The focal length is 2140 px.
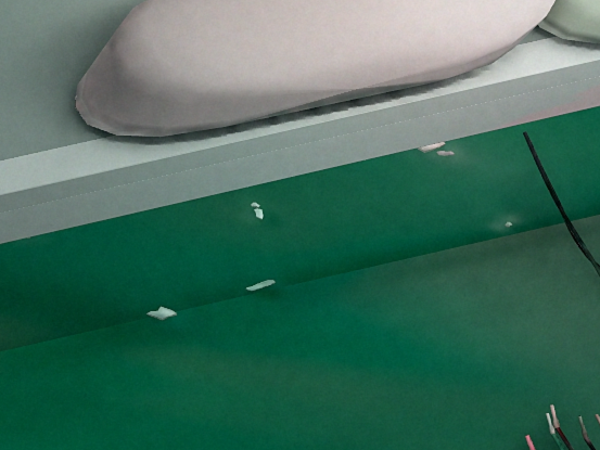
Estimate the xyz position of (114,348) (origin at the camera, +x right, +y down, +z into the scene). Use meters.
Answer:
(-0.133, 0.089, 1.533)

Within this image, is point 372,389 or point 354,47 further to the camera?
point 372,389

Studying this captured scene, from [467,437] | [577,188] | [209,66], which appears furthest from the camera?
[577,188]

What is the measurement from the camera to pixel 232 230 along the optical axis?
1586mm

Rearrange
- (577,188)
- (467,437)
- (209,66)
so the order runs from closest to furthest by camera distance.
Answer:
(209,66) → (467,437) → (577,188)

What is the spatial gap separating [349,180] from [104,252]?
0.193 metres

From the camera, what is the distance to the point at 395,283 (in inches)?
61.55

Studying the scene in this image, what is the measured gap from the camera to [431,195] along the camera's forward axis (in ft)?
5.262

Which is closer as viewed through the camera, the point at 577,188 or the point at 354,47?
the point at 354,47

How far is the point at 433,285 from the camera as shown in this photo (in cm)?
156.3

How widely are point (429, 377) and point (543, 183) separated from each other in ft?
0.619

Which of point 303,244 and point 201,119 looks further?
point 303,244

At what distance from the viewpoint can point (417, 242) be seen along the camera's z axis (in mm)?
1582

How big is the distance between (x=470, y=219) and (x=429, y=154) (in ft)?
0.213

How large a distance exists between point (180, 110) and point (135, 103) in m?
0.023

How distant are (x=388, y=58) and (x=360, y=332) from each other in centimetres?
52.9

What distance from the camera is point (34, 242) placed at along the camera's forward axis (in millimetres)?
1579

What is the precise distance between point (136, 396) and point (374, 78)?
529mm

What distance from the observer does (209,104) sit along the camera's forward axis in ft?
3.393

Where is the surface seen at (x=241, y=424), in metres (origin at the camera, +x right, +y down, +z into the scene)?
(-0.041, 0.140, 1.502)

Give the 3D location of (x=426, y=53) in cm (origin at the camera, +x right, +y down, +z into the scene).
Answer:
(6.2, -8.4, 104.4)

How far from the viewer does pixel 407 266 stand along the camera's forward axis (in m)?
1.571

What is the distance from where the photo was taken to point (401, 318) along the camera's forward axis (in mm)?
1548
